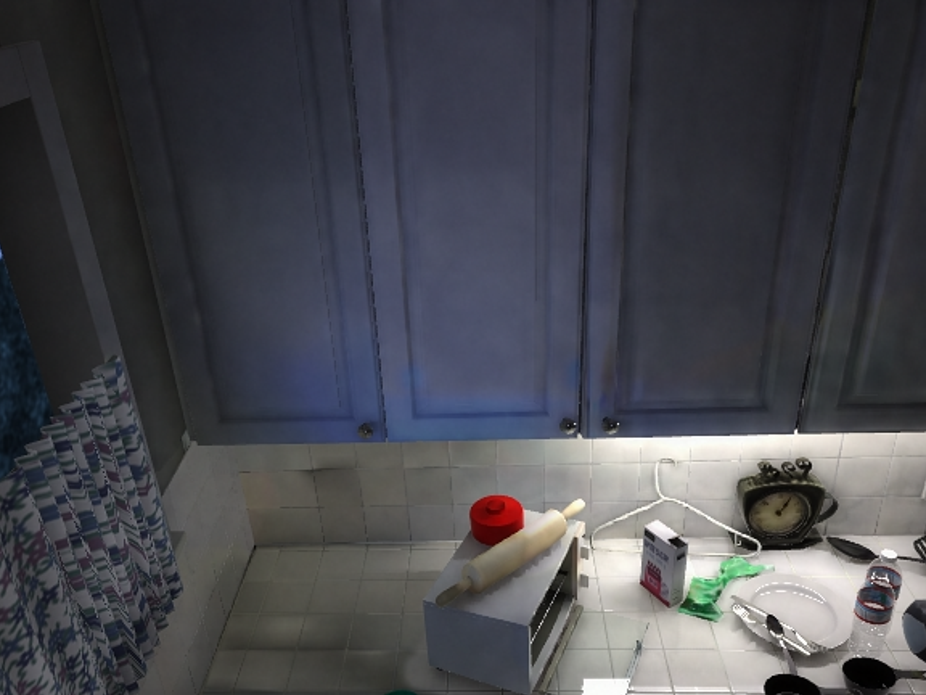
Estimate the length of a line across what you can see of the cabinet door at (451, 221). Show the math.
Physical size ≈ 36.8 cm
Edge pixels: (366, 221), (585, 221)
Apparent size = 585 − 366 = 219 px
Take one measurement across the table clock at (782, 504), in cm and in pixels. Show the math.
Physical size ≈ 23.0 cm
Edge pixels: (739, 508), (837, 500)
Apparent size = √((837 − 739)² + (508 − 500)²) = 98 px
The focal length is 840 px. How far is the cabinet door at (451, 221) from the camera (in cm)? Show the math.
Distance = focal length × physical size / apparent size = 840 × 36.8 / 219 = 141.2 cm
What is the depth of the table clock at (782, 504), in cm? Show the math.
Distance = focal length × physical size / apparent size = 840 × 23.0 / 98 = 197.1 cm
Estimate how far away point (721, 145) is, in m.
1.319
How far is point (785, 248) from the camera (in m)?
1.394
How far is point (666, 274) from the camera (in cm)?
142.6
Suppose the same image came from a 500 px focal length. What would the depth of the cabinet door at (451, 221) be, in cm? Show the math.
Distance = focal length × physical size / apparent size = 500 × 36.8 / 219 = 84.0 cm
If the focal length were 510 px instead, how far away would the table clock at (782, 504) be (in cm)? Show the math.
Distance = focal length × physical size / apparent size = 510 × 23.0 / 98 = 119.7 cm
